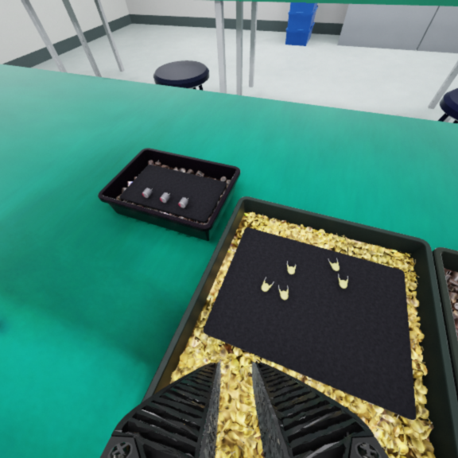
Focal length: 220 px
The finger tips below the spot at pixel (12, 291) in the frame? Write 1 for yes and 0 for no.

1.

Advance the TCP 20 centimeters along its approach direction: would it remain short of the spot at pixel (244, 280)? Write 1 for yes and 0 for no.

0

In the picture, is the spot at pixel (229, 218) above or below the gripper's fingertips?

The spot at pixel (229, 218) appears above the gripper's fingertips in the picture.

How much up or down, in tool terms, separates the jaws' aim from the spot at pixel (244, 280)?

Nudge it 2.3 centimeters up.

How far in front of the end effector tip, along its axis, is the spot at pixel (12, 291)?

Roughly 11.3 centimeters.

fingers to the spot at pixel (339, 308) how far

It measures 11.2 centimeters.

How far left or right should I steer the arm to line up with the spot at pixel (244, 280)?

It comes to 1.0 centimeters to the right.

